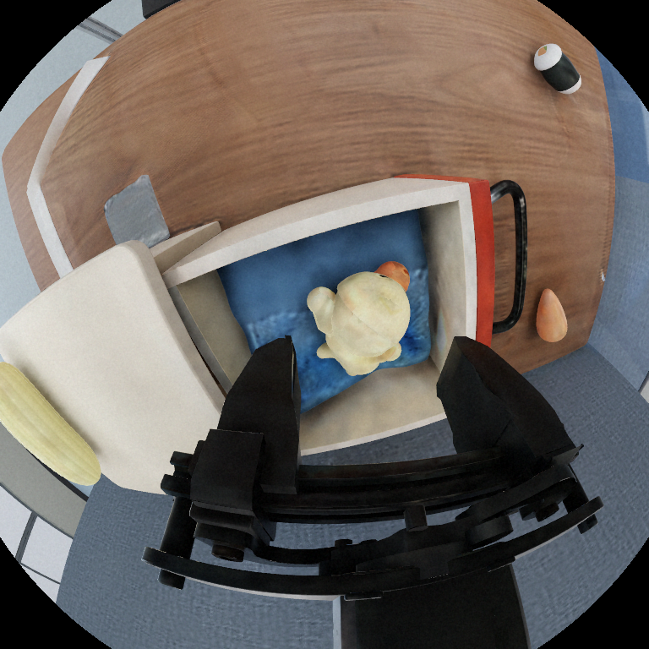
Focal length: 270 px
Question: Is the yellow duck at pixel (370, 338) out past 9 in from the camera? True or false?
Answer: False.

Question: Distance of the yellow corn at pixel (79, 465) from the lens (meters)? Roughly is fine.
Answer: 0.09 m.

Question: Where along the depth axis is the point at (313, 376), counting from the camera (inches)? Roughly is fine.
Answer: 6 in.

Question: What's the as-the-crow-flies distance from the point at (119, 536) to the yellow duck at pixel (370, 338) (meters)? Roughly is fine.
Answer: 0.34 m.

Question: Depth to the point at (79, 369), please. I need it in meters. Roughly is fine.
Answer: 0.08 m.

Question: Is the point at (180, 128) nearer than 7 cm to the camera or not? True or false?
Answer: False.

